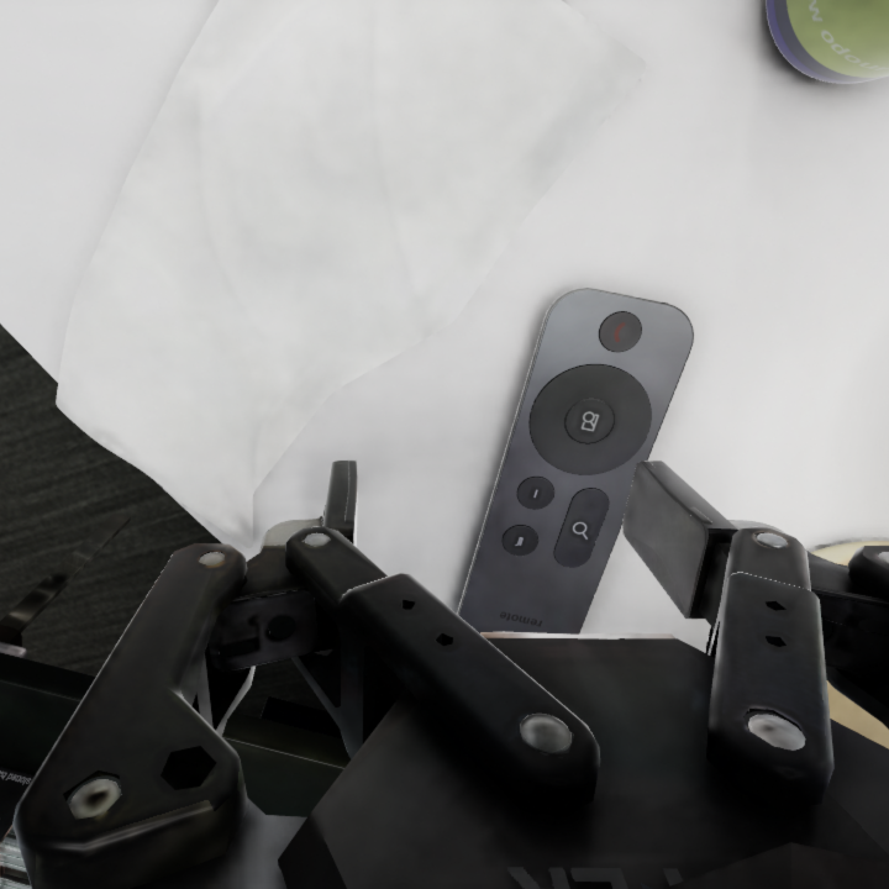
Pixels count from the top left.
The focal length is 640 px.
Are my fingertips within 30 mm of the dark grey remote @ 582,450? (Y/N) N
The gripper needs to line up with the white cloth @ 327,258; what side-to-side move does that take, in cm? left by 4.5 cm
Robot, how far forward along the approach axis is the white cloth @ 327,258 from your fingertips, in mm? around 64 mm
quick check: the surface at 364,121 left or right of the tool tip left
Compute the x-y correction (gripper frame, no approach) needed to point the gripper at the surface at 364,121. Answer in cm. left by 3.3 cm; up by 9.1 cm
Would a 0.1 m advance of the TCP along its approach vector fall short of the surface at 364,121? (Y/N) N
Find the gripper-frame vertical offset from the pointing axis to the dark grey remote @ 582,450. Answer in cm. down by 1.0 cm
